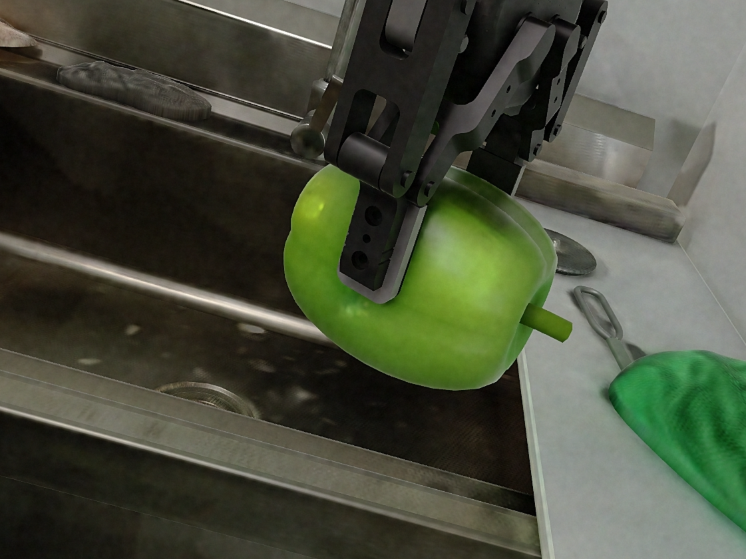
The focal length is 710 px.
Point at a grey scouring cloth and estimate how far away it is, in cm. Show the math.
Location: (194, 105)
Endpoints: (64, 66), (210, 111)
Span in the image = sqrt((210 - 64)^2 + (111 - 66)^2) = 153 px
Physical span ≈ 16.3 cm
Depth = focal length * physical span / span in the image = 710 * 16.3 / 153 = 75.6 cm
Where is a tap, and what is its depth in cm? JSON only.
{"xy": [311, 140], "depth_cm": 73.6}
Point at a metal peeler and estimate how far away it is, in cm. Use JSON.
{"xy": [623, 362], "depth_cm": 53.6}
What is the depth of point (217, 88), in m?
0.851
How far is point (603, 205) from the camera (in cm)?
80.5
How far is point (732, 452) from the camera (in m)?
0.441
